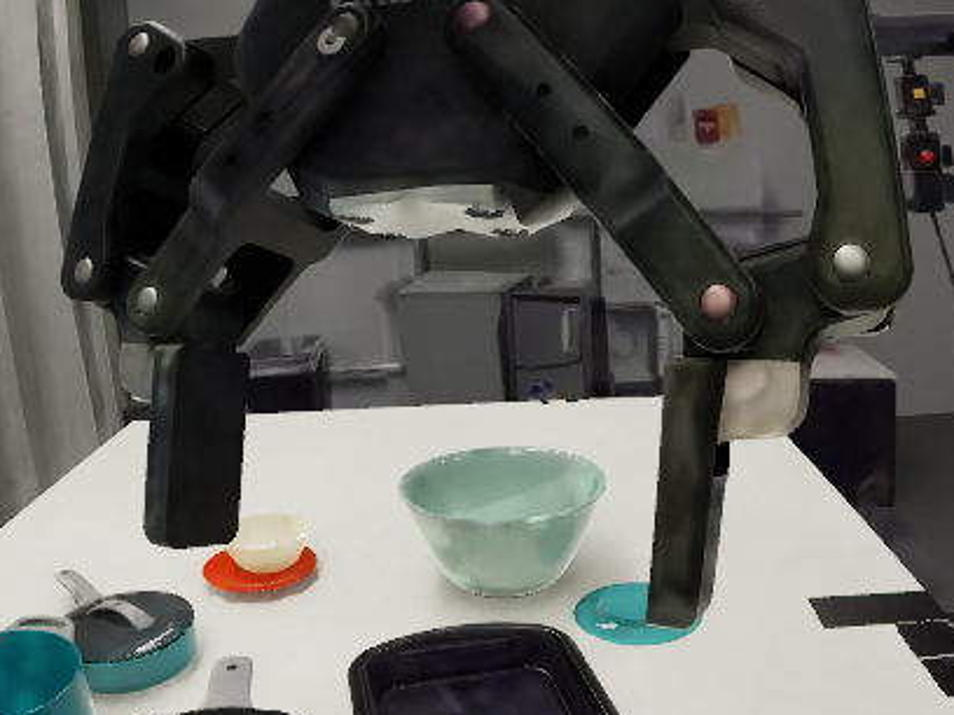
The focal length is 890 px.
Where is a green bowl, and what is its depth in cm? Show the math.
Position in the image: (529, 526)
Edges: (413, 522), (589, 522)
Span in the image = 589 − 413 = 176 px
Actual span ≈ 13.5 cm
Distance from the camera = focal length × actual span ÷ span in the image = 890 × 13.5 ÷ 176 = 68.3 cm
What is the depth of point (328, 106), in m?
0.138
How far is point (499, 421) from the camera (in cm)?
117.7
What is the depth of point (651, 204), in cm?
11.6
